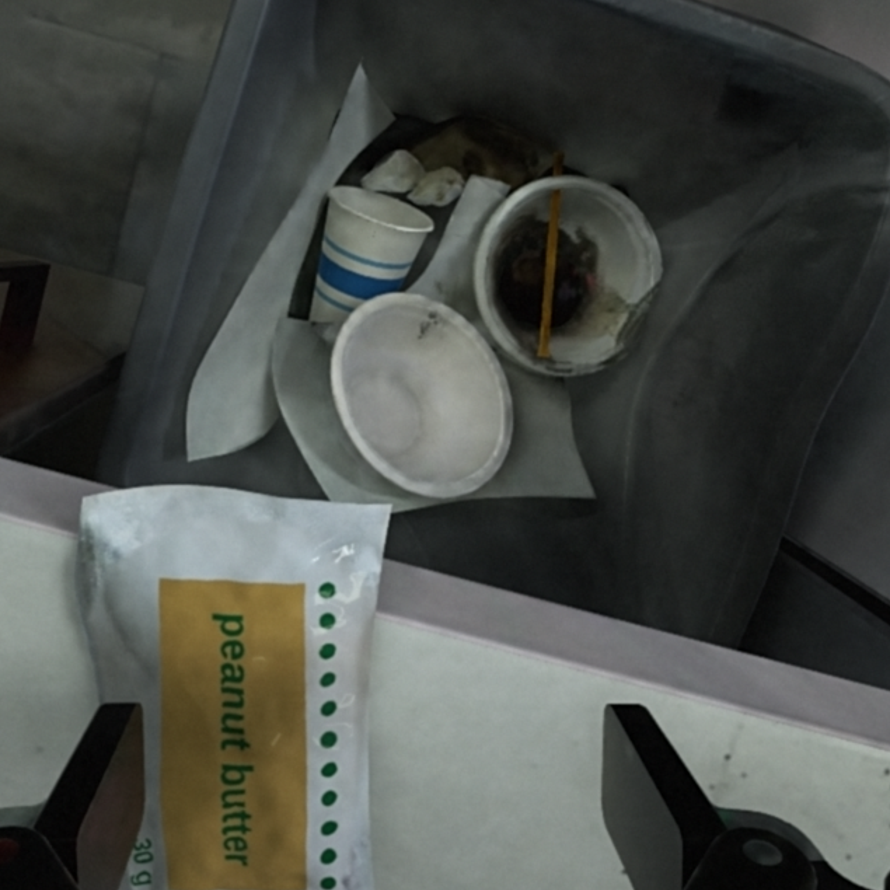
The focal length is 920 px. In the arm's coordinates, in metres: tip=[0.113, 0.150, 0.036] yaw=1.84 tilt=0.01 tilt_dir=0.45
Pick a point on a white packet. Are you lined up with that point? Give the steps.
White packet: pixel (272, 834)
Spot straight below the gripper: (361, 637)
Gap right in the picture ≈ -0.020 m
Gap up in the picture ≈ -0.044 m
Picture right, in the arm's axes = (cos(yaw), sin(yaw)) = (cos(1.84), sin(1.84)) = (-0.266, 0.964)
Picture up, in the arm's axes = (-sin(yaw), cos(yaw)) = (-0.964, -0.266)
Move = gap right * picture right + gap up * picture up = -0.020 * (-0.266, 0.964) + (-0.044) * (-0.964, -0.266) = (0.048, -0.008) m
New position = tip + move = (0.113, 0.150) + (0.048, -0.008) = (0.161, 0.142) m
Length of the move = sqrt(0.048^2 + (-0.008)^2) = 0.049 m
Lined up (within 0.02 m)? 0.049 >= 0.02, so no
